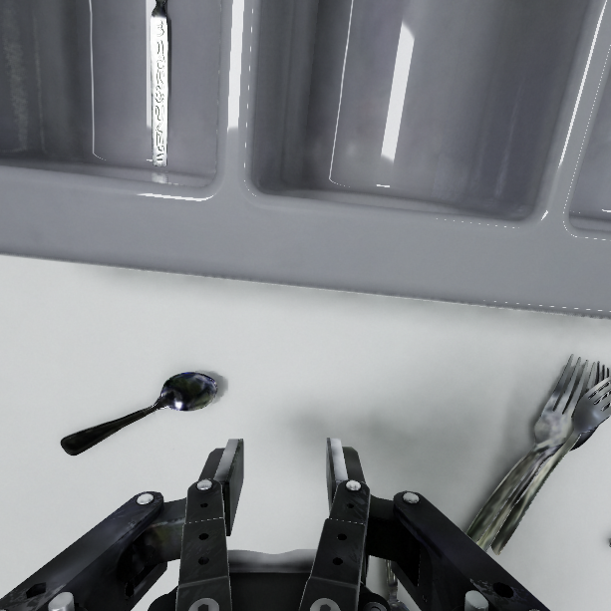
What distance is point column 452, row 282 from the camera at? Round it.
0.16 m
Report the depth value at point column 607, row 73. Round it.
0.14 m
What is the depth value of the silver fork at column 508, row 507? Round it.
0.30 m
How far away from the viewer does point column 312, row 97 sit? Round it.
0.21 m
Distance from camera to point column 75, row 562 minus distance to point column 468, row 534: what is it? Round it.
-0.21 m
